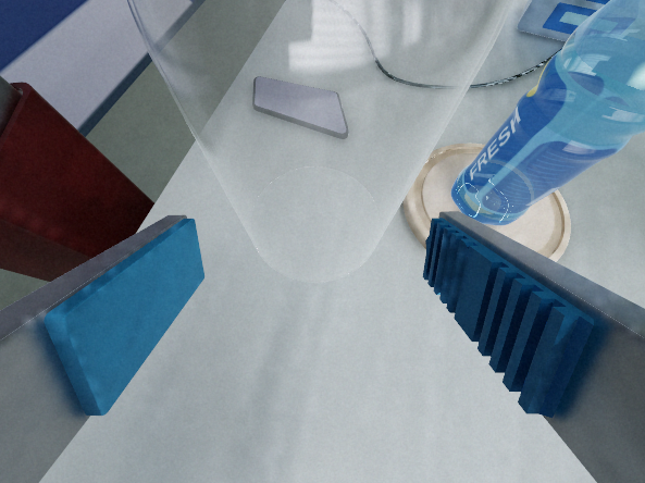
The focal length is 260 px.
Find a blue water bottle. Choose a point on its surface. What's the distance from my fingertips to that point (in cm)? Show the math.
Where the fingertips would meet: pixel (312, 248), depth: about 8.4 cm
Blue water bottle: pixel (555, 123), depth: about 16.6 cm
Forward = object depth - fingertip depth = 16.6 - 8.4 = 8.2 cm
Right of the fingertips: about 15.5 cm
Down from the fingertips: about -7.2 cm
Total distance = sqrt(forward^2 + right^2 + down^2) = sqrt(8.2^2 + 15.5^2 + (-7.2)^2) = 19.0 cm
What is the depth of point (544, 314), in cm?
4.2
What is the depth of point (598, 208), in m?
0.292
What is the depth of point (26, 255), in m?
0.298
